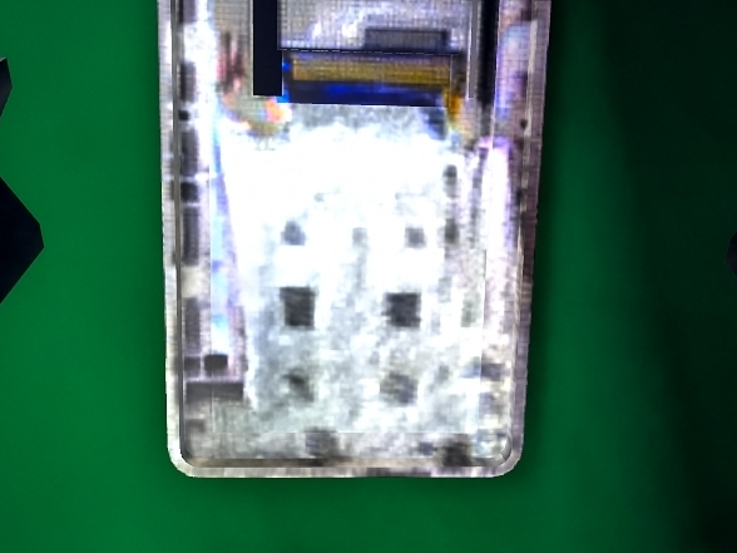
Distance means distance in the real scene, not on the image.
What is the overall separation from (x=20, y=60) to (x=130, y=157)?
0.022 meters

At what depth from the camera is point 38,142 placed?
0.427 feet

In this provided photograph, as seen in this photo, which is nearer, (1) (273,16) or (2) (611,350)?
(1) (273,16)

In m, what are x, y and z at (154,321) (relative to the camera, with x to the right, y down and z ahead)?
(-0.036, 0.008, 0.136)

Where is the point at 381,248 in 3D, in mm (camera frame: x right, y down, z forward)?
(2, -4, 128)

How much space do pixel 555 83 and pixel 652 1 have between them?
0.066 feet

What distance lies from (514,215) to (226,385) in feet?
0.176

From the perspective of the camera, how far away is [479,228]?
0.129 m

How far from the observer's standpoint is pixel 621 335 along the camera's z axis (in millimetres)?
142

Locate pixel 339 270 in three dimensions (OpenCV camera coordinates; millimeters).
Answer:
(-5, -1, 128)

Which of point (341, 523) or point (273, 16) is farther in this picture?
point (341, 523)

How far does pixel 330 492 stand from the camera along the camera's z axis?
0.472ft

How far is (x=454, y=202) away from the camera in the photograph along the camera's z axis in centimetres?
12.8

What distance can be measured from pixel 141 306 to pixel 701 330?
0.318 feet

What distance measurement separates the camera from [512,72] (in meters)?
0.125

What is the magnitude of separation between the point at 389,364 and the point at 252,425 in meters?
0.024

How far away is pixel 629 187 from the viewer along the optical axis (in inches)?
5.41

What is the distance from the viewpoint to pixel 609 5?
13.2 centimetres

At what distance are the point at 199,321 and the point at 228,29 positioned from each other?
1.77 inches

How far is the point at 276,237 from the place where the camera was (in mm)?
127
